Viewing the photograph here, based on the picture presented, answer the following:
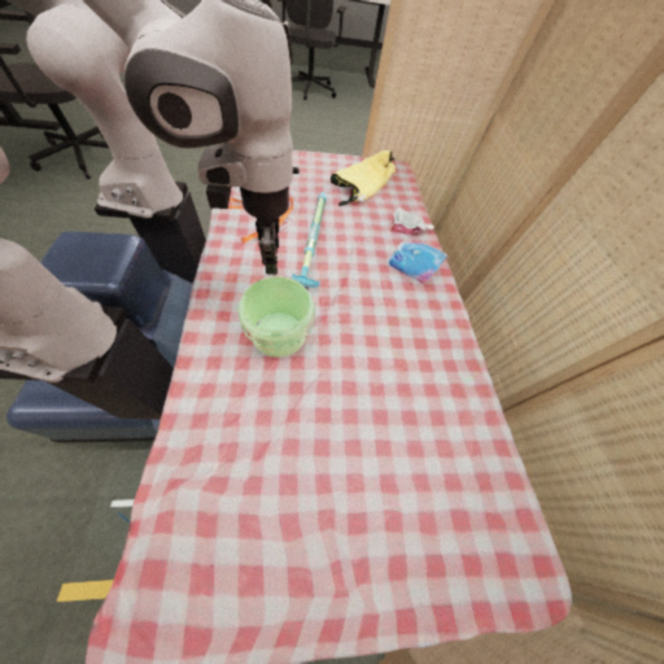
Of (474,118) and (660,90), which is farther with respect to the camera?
(474,118)

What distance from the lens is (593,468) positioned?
27.40 inches

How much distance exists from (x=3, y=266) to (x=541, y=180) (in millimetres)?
1227

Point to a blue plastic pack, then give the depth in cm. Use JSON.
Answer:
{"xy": [420, 266], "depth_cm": 75.7}

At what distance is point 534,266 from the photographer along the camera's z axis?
0.844 metres

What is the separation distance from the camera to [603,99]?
2.206 ft

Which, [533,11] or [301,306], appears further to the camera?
[533,11]

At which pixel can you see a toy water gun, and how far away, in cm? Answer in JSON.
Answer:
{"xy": [302, 279], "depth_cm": 73.1}

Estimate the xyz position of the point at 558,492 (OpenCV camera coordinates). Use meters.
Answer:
(0.647, 0.458, 0.797)

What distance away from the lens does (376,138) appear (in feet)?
3.638

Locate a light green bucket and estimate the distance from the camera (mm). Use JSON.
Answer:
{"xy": [280, 335], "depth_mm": 524}

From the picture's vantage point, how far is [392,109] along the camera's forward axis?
1.032 meters

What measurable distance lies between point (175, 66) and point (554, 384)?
99.7cm

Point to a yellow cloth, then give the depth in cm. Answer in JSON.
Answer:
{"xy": [355, 177], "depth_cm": 100.4}

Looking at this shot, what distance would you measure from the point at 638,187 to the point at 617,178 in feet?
0.190

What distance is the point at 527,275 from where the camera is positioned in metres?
0.870

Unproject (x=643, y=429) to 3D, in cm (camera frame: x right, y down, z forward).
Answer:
(66.0, 20.7, 59.0)

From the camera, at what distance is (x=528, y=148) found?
89.8 centimetres

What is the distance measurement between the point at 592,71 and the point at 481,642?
1.522 m

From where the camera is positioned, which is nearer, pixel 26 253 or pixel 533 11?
pixel 26 253

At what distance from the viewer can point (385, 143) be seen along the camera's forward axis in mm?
1126
